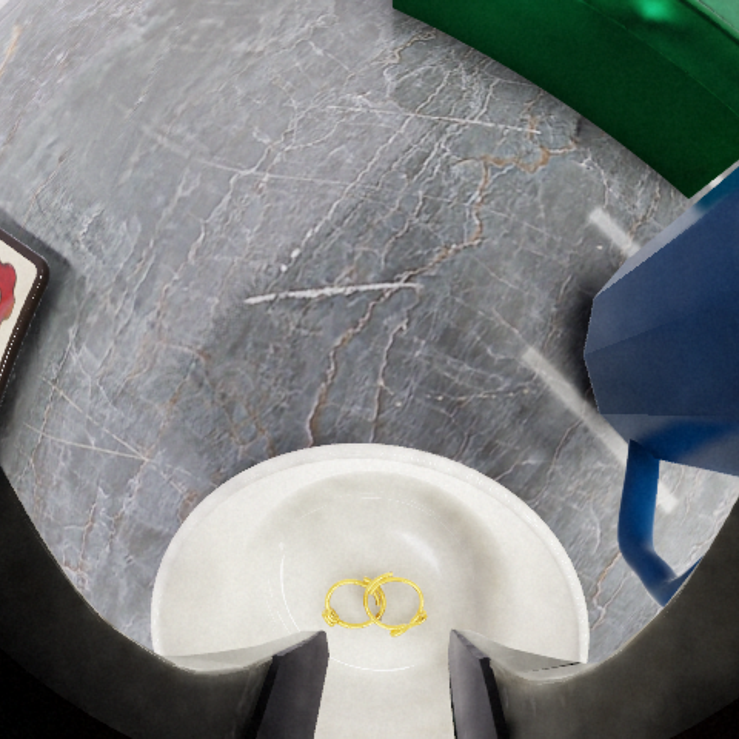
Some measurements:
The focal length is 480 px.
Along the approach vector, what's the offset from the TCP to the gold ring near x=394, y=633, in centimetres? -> 3.1cm
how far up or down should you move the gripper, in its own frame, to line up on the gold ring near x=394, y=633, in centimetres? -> 3.8cm down
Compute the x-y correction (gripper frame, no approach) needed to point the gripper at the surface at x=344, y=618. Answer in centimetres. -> 1.6cm left, 3.9cm down
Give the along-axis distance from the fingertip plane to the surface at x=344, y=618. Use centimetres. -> 3.9cm
